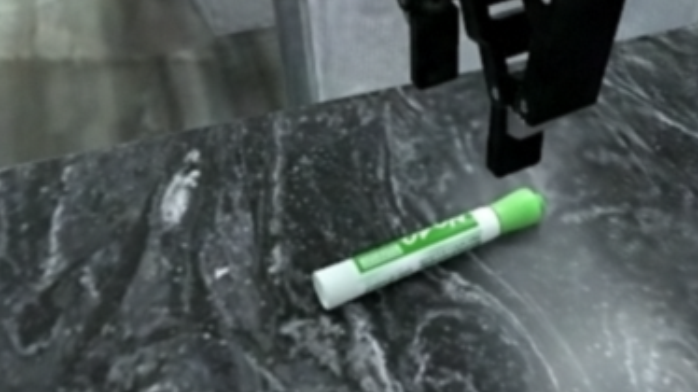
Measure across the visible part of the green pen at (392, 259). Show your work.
True size ≈ 9.3 cm
Edge pixels: (317, 292), (496, 215)
Size in the image = √((496 - 317)² + (292 - 215)²) = 195 px
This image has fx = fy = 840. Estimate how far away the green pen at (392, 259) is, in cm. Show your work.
Depth = focal length · true size / size in the image = 840 · 9.3 / 195 = 40.1 cm
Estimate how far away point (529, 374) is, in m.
0.366
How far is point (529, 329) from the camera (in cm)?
38.4
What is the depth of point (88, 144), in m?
1.935
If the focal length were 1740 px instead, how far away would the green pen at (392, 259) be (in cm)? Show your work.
Depth = focal length · true size / size in the image = 1740 · 9.3 / 195 = 83.0 cm
